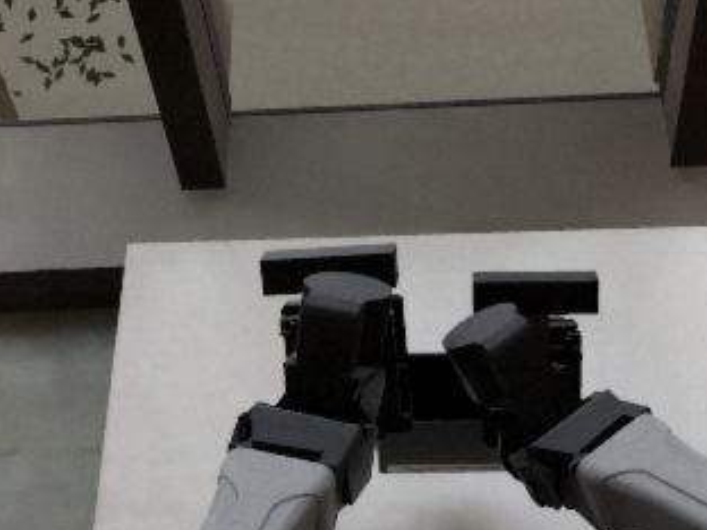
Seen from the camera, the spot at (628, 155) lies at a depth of 7.6 feet.
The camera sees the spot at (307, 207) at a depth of 7.5 feet.
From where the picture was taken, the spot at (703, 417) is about 4.3 feet away.
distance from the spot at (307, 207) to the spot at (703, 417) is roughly 3.5 feet
